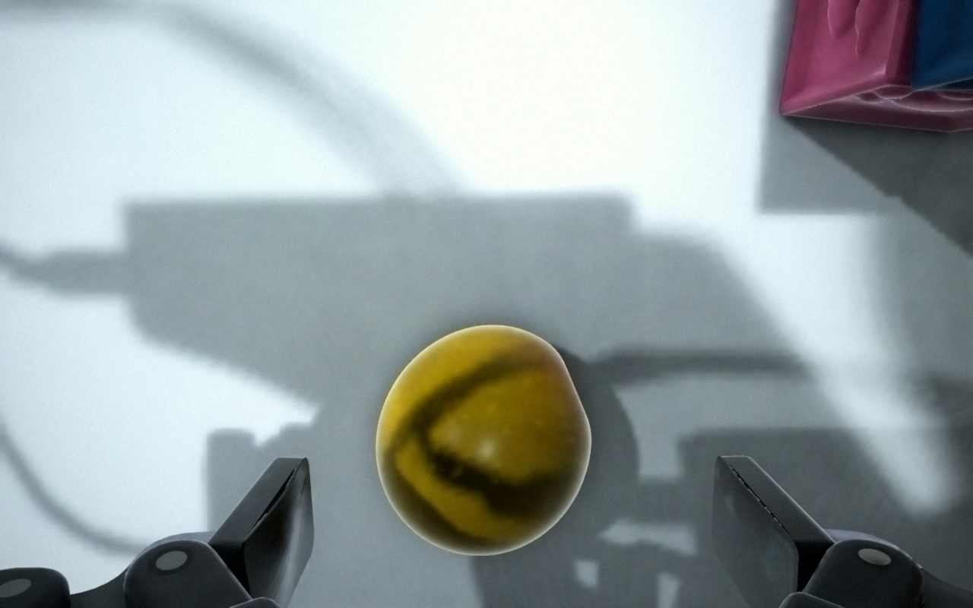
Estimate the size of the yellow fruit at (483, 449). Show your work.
Real size ≈ 5.6 cm
Endpoints: (438, 340), (523, 545)
Apparent size = √((523 − 438)² + (545 − 340)²) = 222 px
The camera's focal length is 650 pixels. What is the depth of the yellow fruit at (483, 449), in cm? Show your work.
Depth = focal length × real size / apparent size = 650 × 5.6 / 222 = 16.4 cm
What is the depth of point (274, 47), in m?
0.187
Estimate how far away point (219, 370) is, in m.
0.204
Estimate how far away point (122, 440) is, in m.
0.208
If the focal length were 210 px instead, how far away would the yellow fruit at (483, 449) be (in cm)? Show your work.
Depth = focal length × real size / apparent size = 210 × 5.6 / 222 = 5.3 cm
